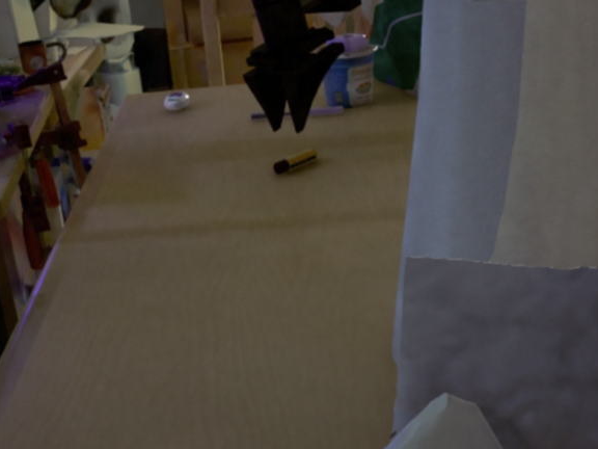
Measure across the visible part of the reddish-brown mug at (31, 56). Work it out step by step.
Physical span ≈ 5.3 cm
Endpoints: (20, 59), (45, 53)
Span in pixels = √((45 - 20)² + (59 - 53)²) = 26 px
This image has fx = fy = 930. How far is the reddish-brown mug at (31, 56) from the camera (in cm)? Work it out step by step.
Distance from the camera = focal length · physical span / span in pixels = 930 · 5.3 / 26 = 189.6 cm
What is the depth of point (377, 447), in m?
0.622
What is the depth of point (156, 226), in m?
1.031
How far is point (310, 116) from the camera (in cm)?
140.3
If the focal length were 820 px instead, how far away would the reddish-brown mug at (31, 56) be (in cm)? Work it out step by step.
Distance from the camera = focal length · physical span / span in pixels = 820 · 5.3 / 26 = 167.2 cm
